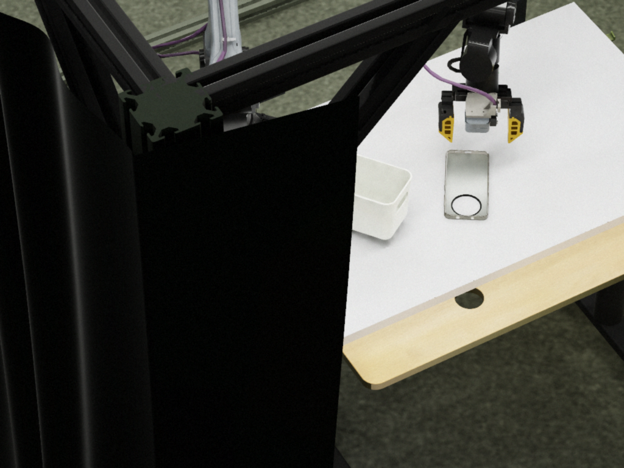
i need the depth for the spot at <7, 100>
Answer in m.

2.74 m.

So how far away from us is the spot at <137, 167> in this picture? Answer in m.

2.51 m.

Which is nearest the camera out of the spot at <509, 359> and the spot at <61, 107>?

The spot at <61, 107>.

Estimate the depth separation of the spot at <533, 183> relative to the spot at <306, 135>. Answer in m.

1.90 m.

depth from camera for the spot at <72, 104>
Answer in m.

2.57 m.

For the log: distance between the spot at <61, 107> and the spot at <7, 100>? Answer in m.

0.13 m.

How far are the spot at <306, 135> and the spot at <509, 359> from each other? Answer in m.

2.50 m.

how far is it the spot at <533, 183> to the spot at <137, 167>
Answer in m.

2.03 m.

